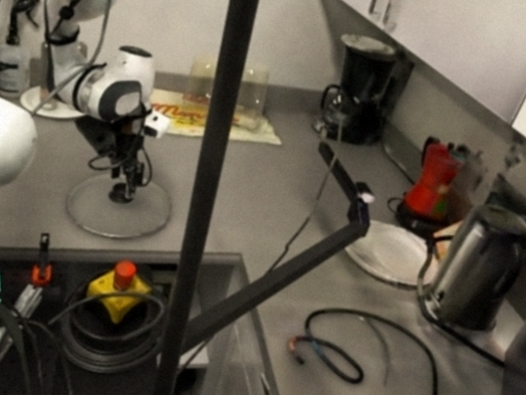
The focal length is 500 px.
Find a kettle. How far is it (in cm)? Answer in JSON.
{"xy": [471, 259], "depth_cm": 100.4}
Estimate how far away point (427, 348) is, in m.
1.006
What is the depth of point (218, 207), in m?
1.294
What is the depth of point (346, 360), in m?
0.953
